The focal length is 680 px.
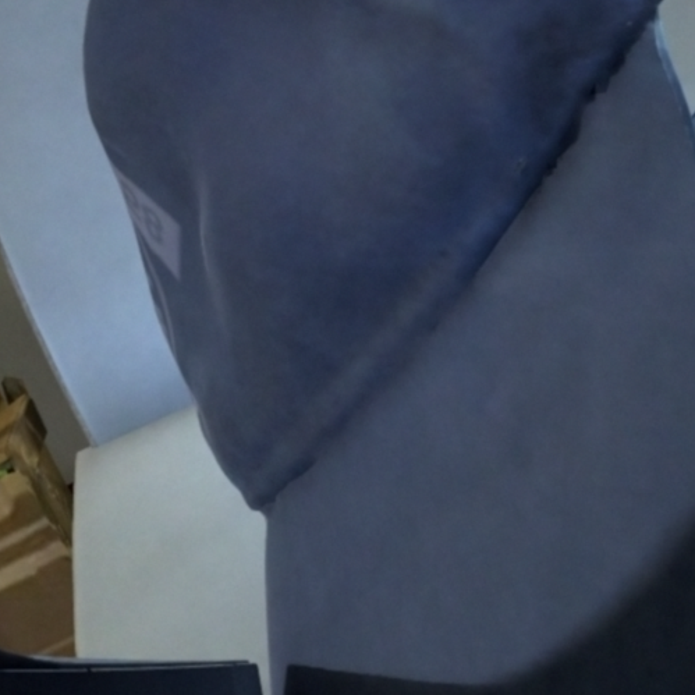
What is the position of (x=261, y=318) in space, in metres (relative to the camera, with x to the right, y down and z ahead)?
(-0.012, -0.004, 0.093)

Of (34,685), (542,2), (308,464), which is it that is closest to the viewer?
(34,685)

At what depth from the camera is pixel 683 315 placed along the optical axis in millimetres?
64

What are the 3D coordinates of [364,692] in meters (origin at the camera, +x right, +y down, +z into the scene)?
(0.002, 0.045, 0.081)

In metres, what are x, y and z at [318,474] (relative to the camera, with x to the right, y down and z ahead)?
(-0.004, 0.019, 0.100)

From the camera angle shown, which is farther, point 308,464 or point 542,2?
point 308,464

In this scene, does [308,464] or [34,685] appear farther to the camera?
[308,464]

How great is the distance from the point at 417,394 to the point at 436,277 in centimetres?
1.5

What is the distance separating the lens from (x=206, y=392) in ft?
0.36

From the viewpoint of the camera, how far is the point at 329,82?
0.08m

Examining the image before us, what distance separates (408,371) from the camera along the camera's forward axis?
8.8cm

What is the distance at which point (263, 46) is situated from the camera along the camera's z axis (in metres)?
0.09

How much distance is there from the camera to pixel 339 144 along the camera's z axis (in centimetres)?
8.3

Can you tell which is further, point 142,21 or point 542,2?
point 142,21

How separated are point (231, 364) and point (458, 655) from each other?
5.5 cm

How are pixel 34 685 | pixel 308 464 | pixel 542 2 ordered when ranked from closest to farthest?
pixel 34 685 → pixel 542 2 → pixel 308 464

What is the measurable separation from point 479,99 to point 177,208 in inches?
2.31

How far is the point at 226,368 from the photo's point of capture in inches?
4.14

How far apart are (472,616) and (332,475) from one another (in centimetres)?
3.3

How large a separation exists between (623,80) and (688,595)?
0.06m

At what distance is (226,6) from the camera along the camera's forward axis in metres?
0.10

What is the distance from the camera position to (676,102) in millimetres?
70

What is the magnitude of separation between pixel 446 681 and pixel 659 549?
30 millimetres
